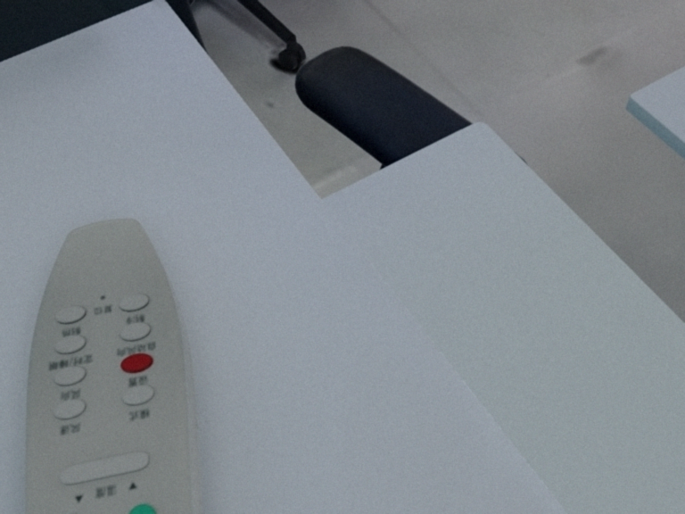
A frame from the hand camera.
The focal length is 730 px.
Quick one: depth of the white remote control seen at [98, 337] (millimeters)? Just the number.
194
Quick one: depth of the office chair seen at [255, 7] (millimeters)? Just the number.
1717
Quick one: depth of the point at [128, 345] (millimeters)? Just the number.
192
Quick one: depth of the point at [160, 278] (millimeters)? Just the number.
203
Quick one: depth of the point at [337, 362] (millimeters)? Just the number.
206
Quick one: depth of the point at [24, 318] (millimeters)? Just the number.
219
